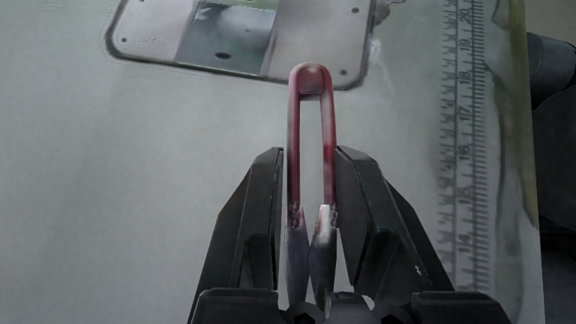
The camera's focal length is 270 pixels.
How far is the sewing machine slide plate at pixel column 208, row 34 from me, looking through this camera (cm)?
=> About 18.3 cm.
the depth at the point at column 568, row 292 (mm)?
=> About 220 mm.
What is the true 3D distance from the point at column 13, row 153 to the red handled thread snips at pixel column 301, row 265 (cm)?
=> About 19.1 cm.
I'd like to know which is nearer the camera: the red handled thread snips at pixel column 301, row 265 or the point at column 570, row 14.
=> The red handled thread snips at pixel column 301, row 265.
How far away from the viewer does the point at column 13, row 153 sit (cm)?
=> About 16.3 cm.
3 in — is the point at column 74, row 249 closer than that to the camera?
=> No.
